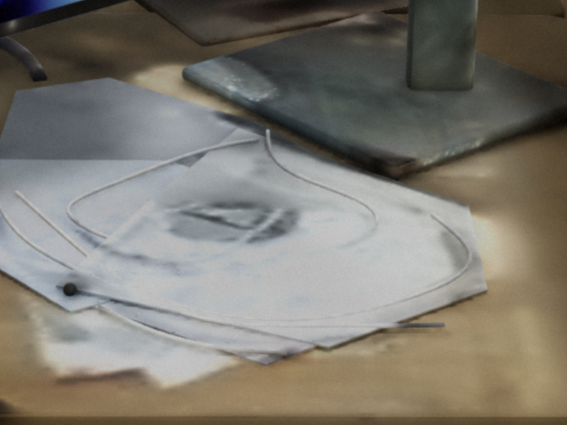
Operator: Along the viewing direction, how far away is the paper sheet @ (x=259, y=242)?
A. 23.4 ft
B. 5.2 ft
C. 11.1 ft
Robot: B. 5.2 ft
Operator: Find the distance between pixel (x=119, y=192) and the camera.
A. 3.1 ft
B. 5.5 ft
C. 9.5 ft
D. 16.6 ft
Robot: B. 5.5 ft
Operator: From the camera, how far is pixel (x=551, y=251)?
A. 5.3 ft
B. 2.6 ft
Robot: A. 5.3 ft
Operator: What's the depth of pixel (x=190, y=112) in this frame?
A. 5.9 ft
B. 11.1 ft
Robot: A. 5.9 ft
